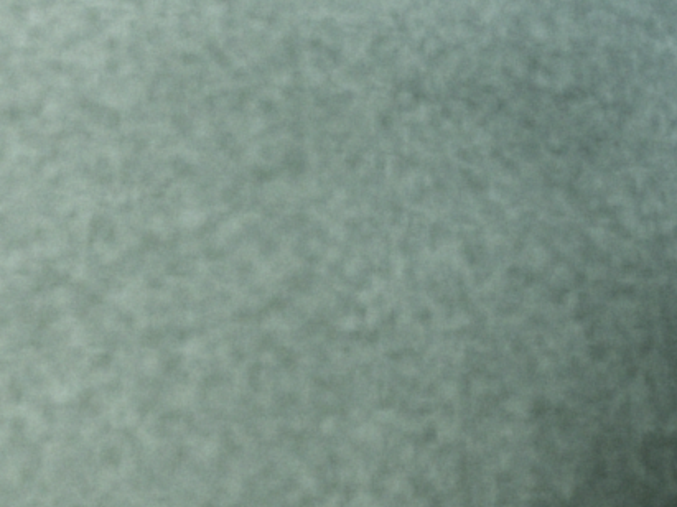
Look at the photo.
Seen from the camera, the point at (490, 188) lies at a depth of 53.8 cm.
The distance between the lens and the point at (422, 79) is 54.6 cm.
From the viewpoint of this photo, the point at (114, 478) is 49.5 cm away.
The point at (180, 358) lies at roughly 50.8 cm from the camera.
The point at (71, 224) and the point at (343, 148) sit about 14.3 cm from each other.
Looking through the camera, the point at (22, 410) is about 49.8 cm away.
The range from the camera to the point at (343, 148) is 53.5 cm.
